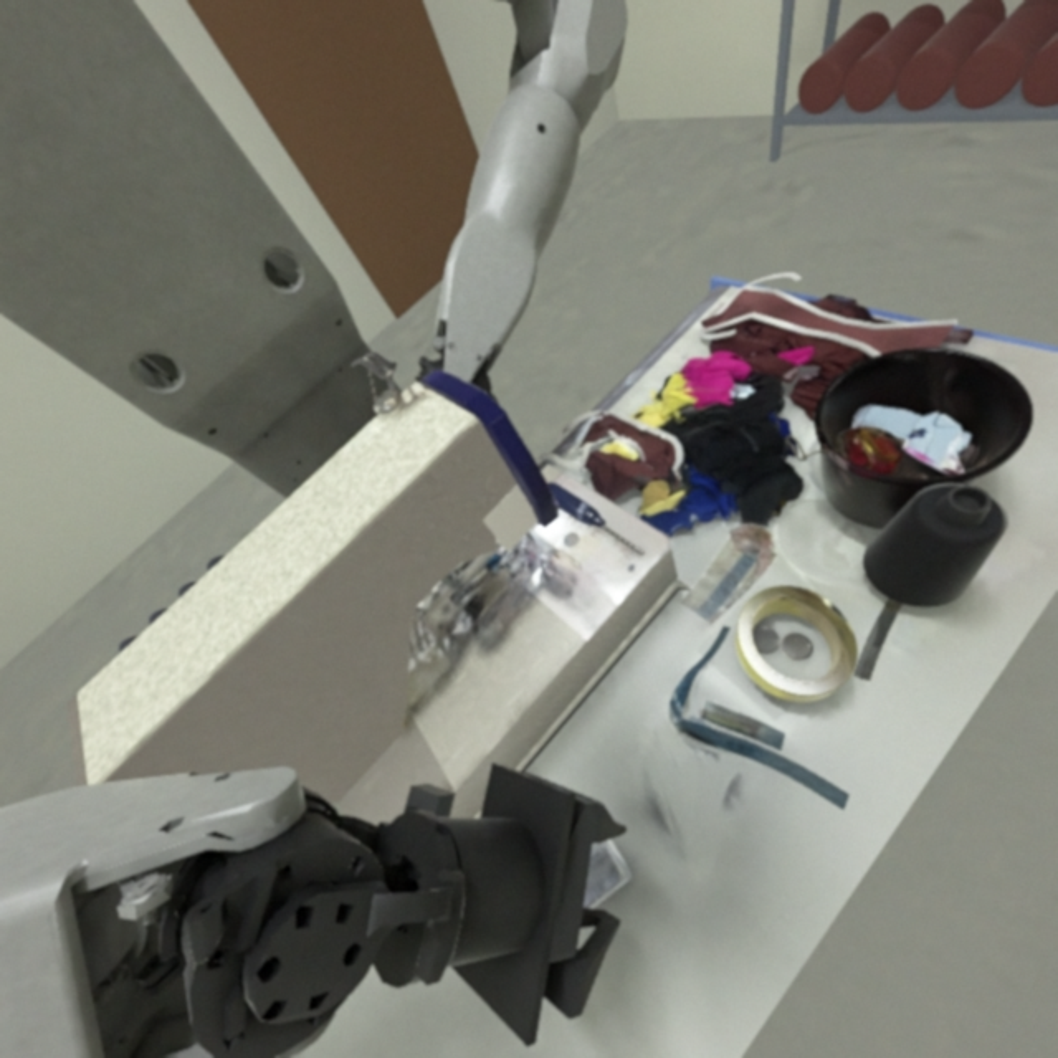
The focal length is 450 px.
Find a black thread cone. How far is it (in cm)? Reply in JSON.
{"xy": [919, 552], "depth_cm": 37.2}
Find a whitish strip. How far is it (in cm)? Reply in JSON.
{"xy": [724, 569], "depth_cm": 51.3}
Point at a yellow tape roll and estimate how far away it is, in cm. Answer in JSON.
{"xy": [842, 657], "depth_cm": 39.3}
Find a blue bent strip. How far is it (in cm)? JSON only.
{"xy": [695, 731], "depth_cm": 44.0}
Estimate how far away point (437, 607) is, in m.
0.494
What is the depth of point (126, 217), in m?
0.288
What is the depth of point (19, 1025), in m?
0.132
